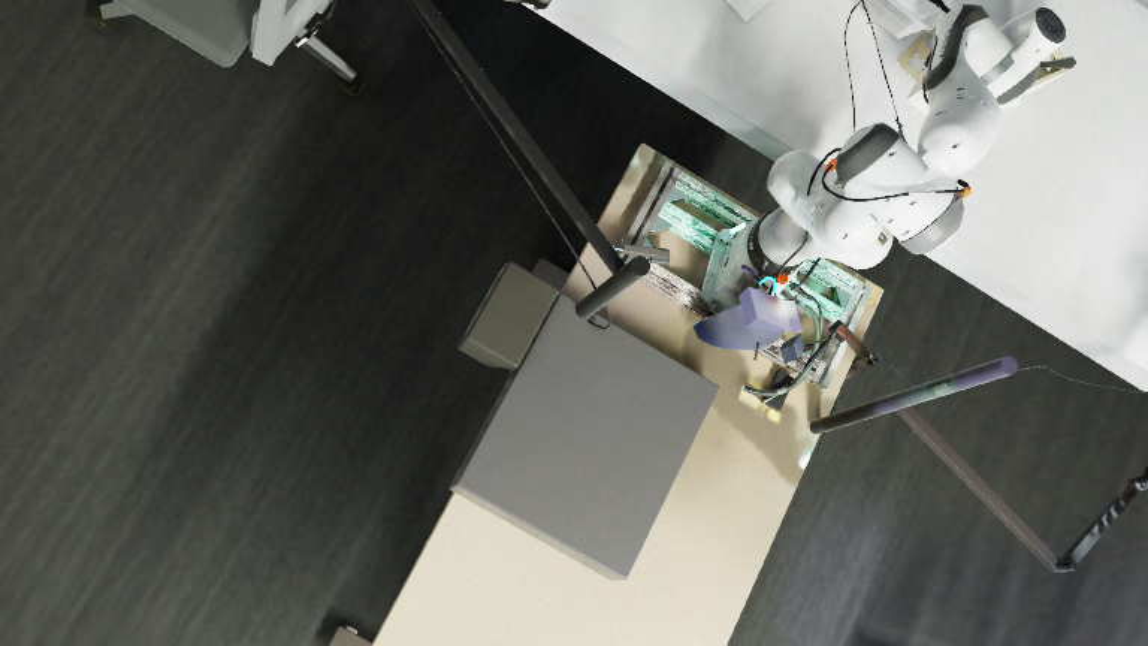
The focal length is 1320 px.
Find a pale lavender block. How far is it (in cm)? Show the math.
Pixel: (757, 304)
Endpoints: (741, 306), (798, 312)
Size in the image = √((798 − 741)² + (312 − 306)²) = 57 px
True size ≈ 10.4 cm
Distance = focal length × true size ÷ size in the image = 1320 × 10.4 ÷ 57 = 240.8 cm
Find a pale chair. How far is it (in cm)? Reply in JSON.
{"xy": [233, 27], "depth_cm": 275.8}
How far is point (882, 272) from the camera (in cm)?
384.4
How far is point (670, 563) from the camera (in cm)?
252.8
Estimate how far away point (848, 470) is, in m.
3.695
